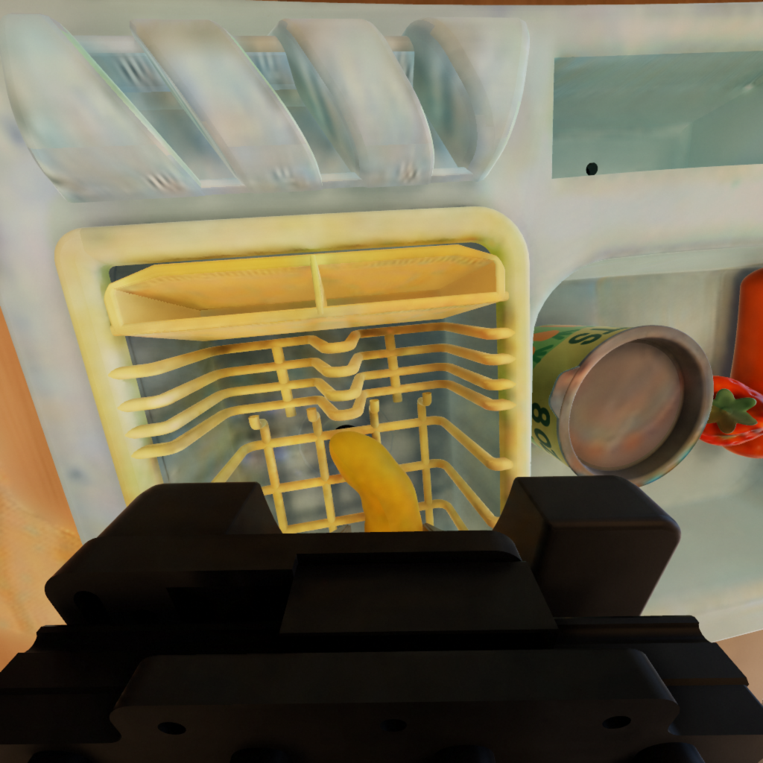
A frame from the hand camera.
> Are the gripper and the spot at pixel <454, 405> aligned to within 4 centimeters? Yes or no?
no
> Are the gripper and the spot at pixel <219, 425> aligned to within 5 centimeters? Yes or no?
no
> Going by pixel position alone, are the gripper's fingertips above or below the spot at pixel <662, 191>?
In the picture, the gripper's fingertips are below the spot at pixel <662, 191>.
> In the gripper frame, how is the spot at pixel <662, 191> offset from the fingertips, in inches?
You'd move 3.6 inches right, 5.8 inches up and 0.3 inches forward.
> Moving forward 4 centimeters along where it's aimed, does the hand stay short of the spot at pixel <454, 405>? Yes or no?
no
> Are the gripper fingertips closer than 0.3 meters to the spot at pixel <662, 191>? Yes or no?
yes
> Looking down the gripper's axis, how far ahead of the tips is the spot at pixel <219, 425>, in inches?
The spot at pixel <219, 425>: 0.4 inches.
